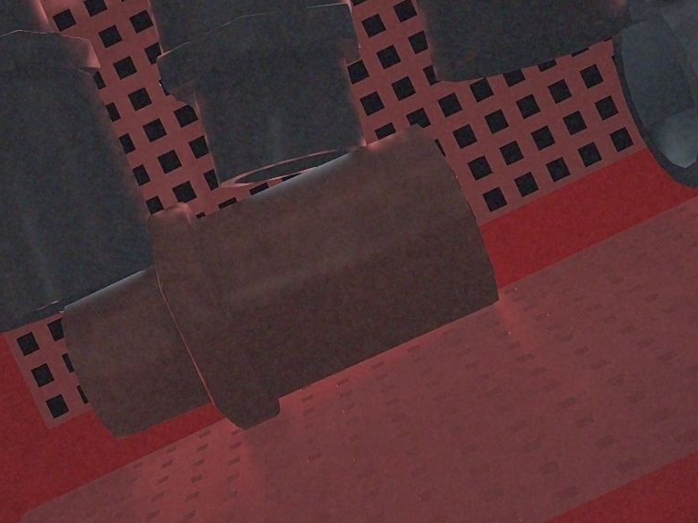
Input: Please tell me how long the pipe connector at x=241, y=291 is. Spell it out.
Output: Eight centimetres
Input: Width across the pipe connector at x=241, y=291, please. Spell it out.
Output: Four centimetres
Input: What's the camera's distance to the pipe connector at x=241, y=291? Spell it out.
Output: Seventeen centimetres
